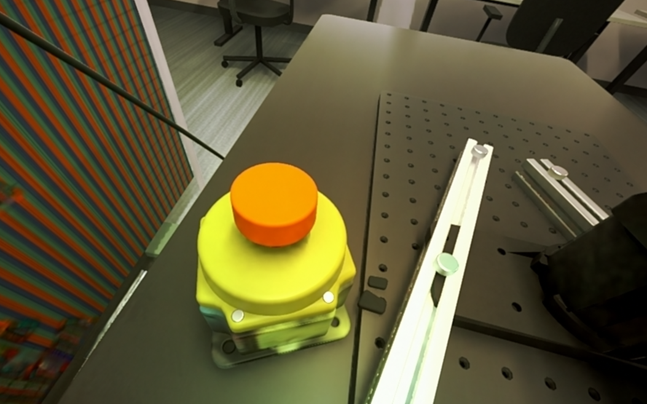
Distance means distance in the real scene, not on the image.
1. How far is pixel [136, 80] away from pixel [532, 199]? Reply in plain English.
The distance of pixel [136, 80] from pixel [532, 199] is about 97.6cm.
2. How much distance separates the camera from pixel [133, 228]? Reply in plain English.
The camera's distance to pixel [133, 228] comes out to 84.9cm.
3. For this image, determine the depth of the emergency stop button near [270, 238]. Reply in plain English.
The z-distance from the camera to the emergency stop button near [270, 238] is 10.9cm.
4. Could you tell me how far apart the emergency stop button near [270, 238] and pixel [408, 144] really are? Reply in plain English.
Measured point to point, the emergency stop button near [270, 238] and pixel [408, 144] are 23.7cm apart.
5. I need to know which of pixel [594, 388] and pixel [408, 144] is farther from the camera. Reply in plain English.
Ranking pixel [594, 388] and pixel [408, 144] by depth, the farther comes out as pixel [408, 144].
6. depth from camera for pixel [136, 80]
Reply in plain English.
From where the picture was taken, pixel [136, 80] is about 76.5cm away.
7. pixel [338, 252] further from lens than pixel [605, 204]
No
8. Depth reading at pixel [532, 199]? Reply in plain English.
Pixel [532, 199] sits 25.6cm from the camera.
